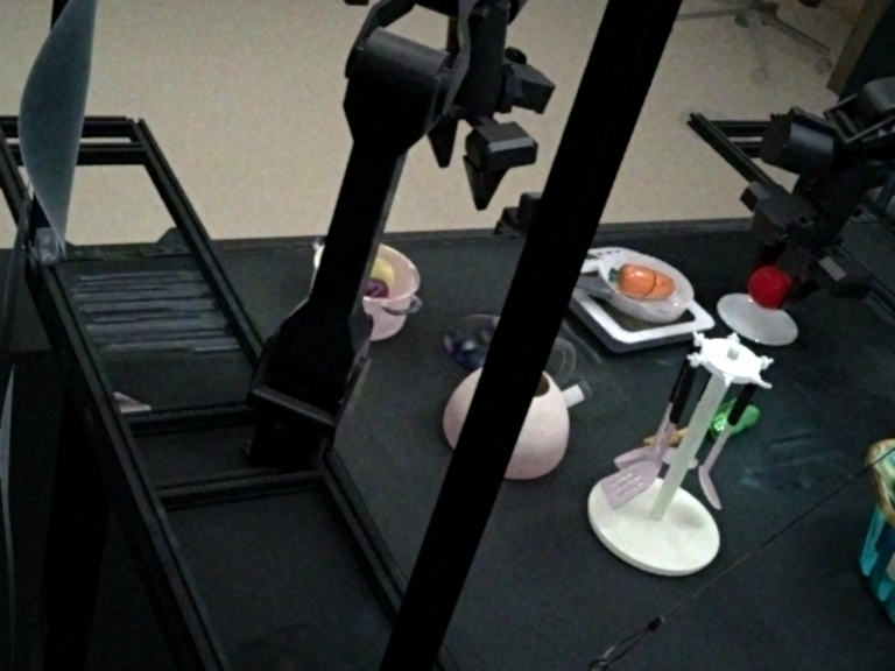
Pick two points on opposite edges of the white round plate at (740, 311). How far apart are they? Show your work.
True span ≈ 9.9 cm
Edge pixels: (718, 302), (795, 338)
Span in the image = √((795 − 718)² + (338 − 302)²) = 85 px
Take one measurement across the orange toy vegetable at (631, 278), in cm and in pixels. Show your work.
True span ≈ 5.4 cm
Edge pixels: (608, 275), (655, 283)
Span in the image = √((655 − 608)² + (283 − 275)²) = 48 px
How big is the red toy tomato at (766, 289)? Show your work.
True span ≈ 5.0 cm
Edge pixels: (758, 306), (777, 268)
Span in the image = √((777 − 758)² + (306 − 268)²) = 42 px
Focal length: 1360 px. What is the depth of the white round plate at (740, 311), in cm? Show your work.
Depth = focal length × true span / span in the image = 1360 × 9.9 / 85 = 158.4 cm
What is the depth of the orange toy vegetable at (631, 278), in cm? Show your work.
Depth = focal length × true span / span in the image = 1360 × 5.4 / 48 = 153.0 cm
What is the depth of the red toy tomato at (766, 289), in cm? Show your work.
Depth = focal length × true span / span in the image = 1360 × 5.0 / 42 = 161.9 cm
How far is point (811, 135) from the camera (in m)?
1.457
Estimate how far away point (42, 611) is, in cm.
153.7
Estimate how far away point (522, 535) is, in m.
1.227
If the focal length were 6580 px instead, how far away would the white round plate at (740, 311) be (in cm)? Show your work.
Depth = focal length × true span / span in the image = 6580 × 9.9 / 85 = 766.4 cm
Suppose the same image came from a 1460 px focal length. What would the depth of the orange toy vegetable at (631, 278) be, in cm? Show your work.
Depth = focal length × true span / span in the image = 1460 × 5.4 / 48 = 164.3 cm
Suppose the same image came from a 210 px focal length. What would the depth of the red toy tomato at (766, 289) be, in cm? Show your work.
Depth = focal length × true span / span in the image = 210 × 5.0 / 42 = 25.0 cm
